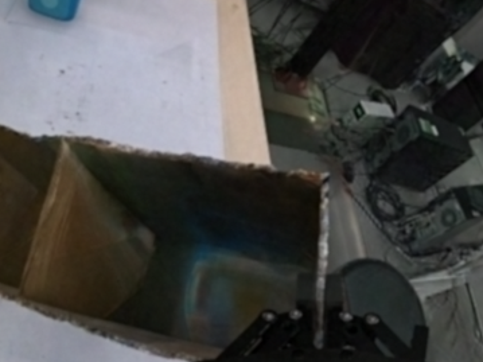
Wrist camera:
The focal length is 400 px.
What's the actual width of the computer seen at (413, 131)? Answer in m. Tell me briefly.
Width-wise, the computer seen at (413, 131) comes in at 0.45 metres.

